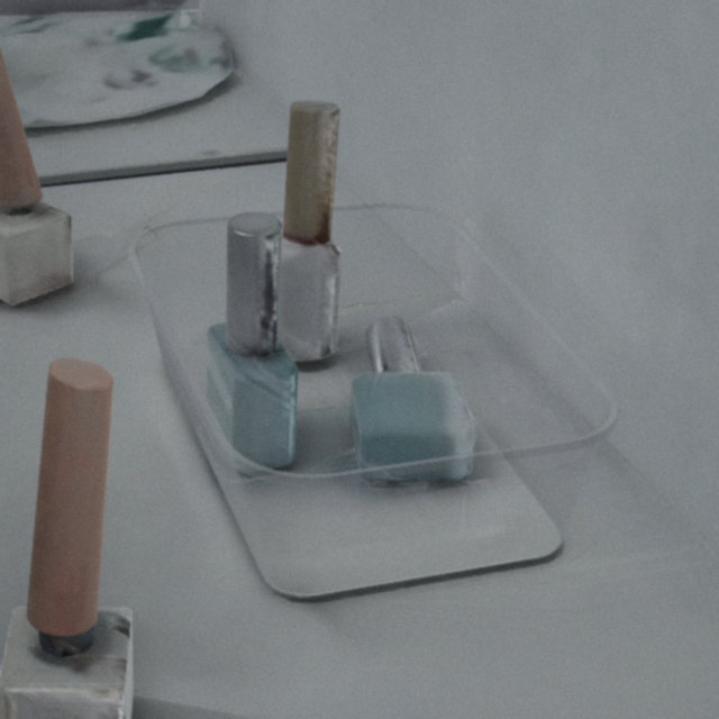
From the look of it, the surface at x=172, y=55 is 742mm from the camera.
The camera is separated from the surface at x=324, y=297 by 506mm.
From the lens, the surface at x=220, y=364 is about 456mm away.
In this image, the depth of the surface at x=103, y=631 is roughly 356mm.
Between the surface at x=349, y=591 and the surface at x=293, y=239, the one more in the foreground is the surface at x=349, y=591.
The surface at x=23, y=648 lies at roughly 349mm from the camera.
distance from the surface at x=220, y=364 to the surface at x=349, y=591 is roughly 80mm
The real-world distance between the surface at x=23, y=648 and the surface at x=103, y=631 is approximately 18mm.
